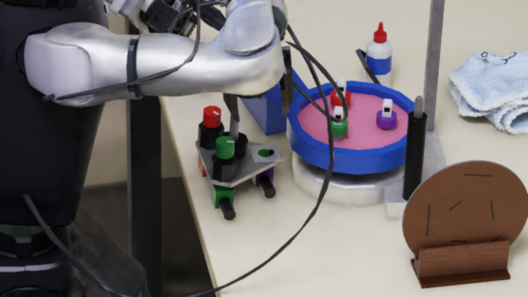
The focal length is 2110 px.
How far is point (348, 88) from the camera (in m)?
2.564
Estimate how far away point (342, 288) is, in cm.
236.4
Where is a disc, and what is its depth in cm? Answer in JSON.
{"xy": [450, 203], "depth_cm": 233.4}
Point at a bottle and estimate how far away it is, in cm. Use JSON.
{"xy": [377, 73], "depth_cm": 267.9}
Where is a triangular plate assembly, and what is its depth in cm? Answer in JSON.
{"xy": [218, 156], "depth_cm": 244.5}
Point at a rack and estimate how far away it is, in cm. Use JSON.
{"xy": [439, 262], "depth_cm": 236.9}
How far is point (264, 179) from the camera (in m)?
2.507
